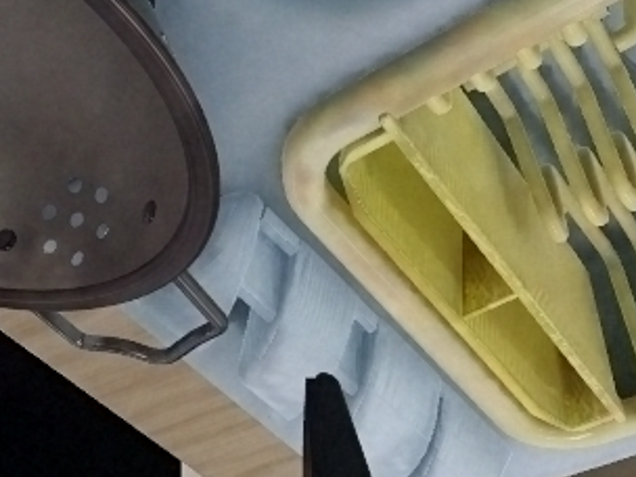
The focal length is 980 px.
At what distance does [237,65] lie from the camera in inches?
6.79

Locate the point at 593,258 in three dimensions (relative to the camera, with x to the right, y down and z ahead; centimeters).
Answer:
(7.8, 0.6, 28.4)

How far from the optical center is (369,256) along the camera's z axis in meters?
0.201

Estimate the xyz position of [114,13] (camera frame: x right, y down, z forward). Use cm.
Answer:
(-2.3, -2.5, 10.9)

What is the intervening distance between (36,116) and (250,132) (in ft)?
0.129

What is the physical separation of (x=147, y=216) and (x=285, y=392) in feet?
0.229

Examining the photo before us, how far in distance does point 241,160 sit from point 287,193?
11mm

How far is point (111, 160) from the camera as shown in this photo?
0.167 metres

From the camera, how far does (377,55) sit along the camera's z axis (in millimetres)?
172

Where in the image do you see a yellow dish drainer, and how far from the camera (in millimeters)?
[542, 381], 249 millimeters

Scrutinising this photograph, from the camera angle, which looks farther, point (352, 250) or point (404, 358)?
point (404, 358)

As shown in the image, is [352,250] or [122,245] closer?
[122,245]

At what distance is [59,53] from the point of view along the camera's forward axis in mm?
162

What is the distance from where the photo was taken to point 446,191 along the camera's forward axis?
0.186m

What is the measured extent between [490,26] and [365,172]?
41 millimetres

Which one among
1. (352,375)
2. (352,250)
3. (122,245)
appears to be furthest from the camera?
(352,375)

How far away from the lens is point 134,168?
6.43 inches

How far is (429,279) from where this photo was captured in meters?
0.207
